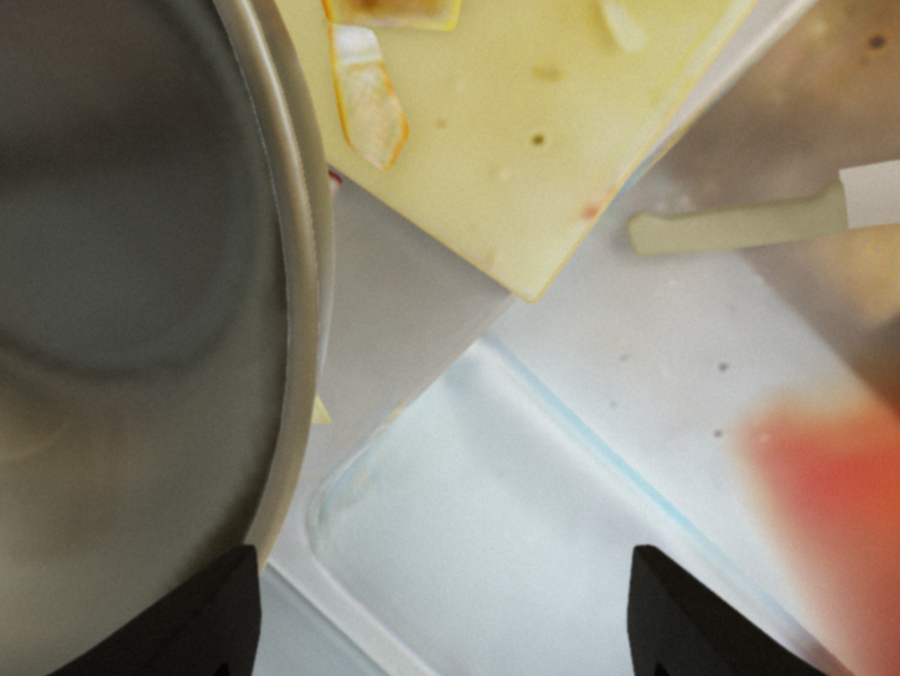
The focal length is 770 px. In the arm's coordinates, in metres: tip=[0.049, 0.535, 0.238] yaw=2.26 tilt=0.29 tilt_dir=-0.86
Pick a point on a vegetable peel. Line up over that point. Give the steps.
Vegetable peel: at (375, 93)
Going straight down, the gripper lands at: (611, 203)
Error right in the picture ≈ -0.092 m
Error up in the picture ≈ 0.041 m
Picture right, in the arm's axes = (cos(yaw), sin(yaw)) = (cos(2.26), sin(2.26)) = (-0.636, 0.772)
Picture up, in the arm's axes = (-sin(yaw), cos(yaw)) = (-0.772, -0.636)
Move = error right × picture right + error up × picture up = -0.092 × (-0.636, 0.772) + 0.041 × (-0.772, -0.636) = (0.027, -0.097) m
Target = tip + move = (0.049, 0.535) + (0.027, -0.097) = (0.076, 0.438) m
Distance to move = √(0.027² + (-0.097)²) = 0.101 m
Lined up to begin with (within 0.02 m)? 0.101 ≥ 0.02, so no
